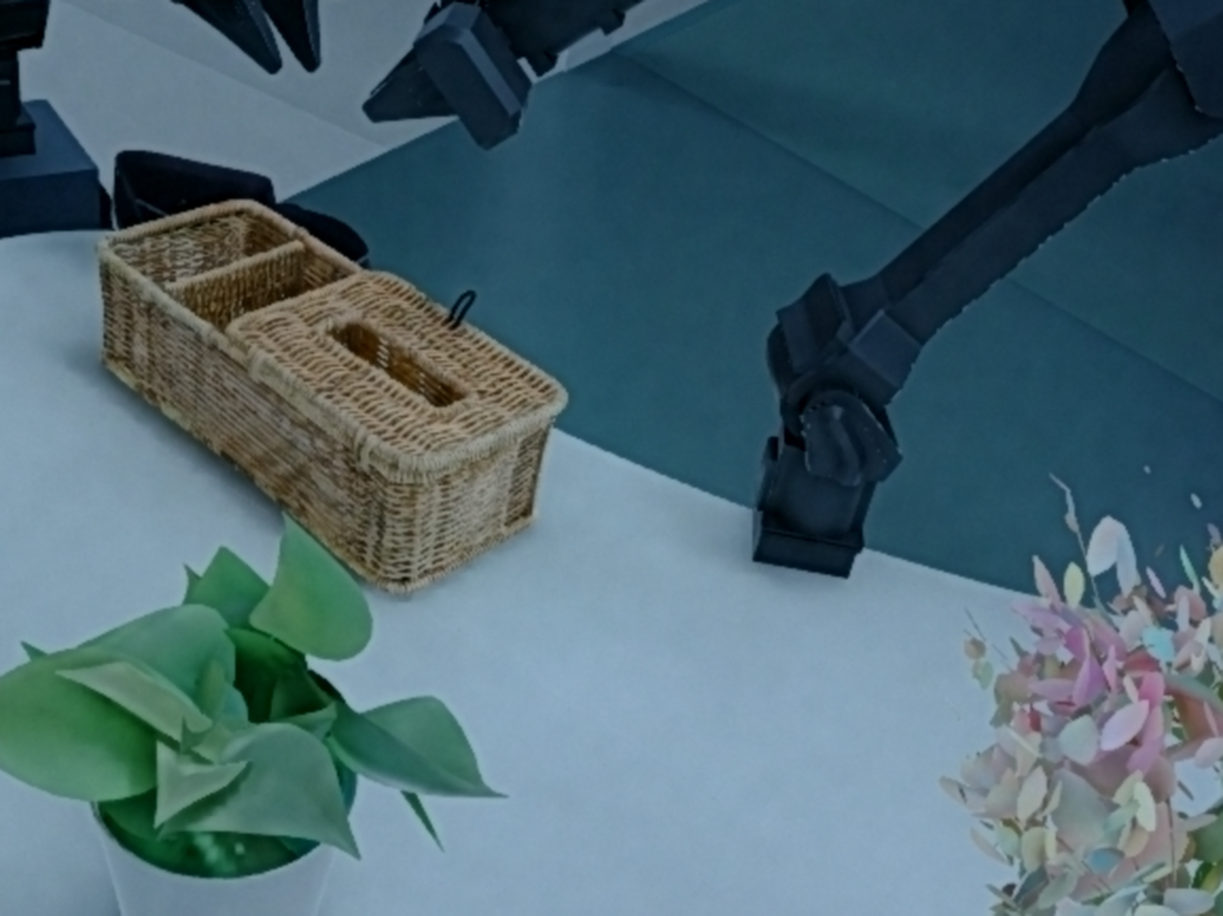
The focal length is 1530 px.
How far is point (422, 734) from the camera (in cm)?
64.6
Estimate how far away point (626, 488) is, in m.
1.014
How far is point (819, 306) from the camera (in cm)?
89.3
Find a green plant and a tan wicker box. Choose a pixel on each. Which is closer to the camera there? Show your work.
Green plant: at (210, 798), depth ≈ 56.6 cm
Tan wicker box: at (164, 340), depth ≈ 97.7 cm
Comparison: 56.6 < 97.7
Answer: green plant
